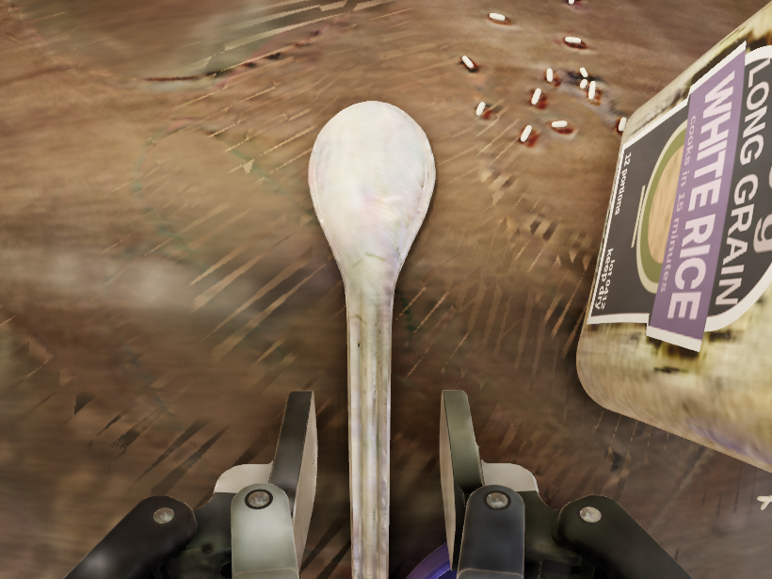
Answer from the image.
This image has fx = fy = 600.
[request] Are the gripper and the spot at (385, 137) aligned to within 4 cm? Return a boolean.
[reply] false
[request] What translation, sideways and vertical only, points the jaws at the light spoon at (377, 151), in cm?
[reply] left: 0.0 cm, up: 6.3 cm
[request] Distance the end effector must still advance to come level with the light spoon at (377, 151), in cm?
[reply] 4.0 cm
[request] How far from the tips of my gripper is the spot at (608, 145), in cm?
[reply] 11.1 cm
[request] what's the forward distance to the spot at (385, 137) from the fingertips along the gripper's pointing direction
Report lengths in cm.
[reply] 4.3 cm
